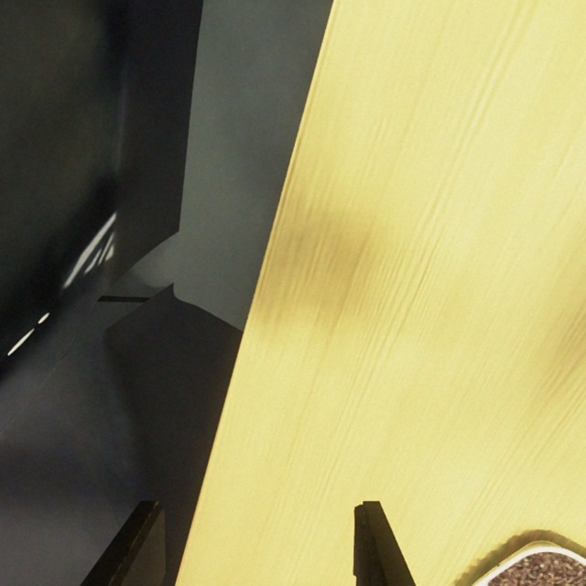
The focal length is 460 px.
In the gripper's frame, the white divided dish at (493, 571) sits relative to its pointing line, up or down, at 16.3 centimetres down.
In this image, the depth of the white divided dish is roughly 40.3 centimetres.
Relative to the end effector, the white divided dish falls on the right.
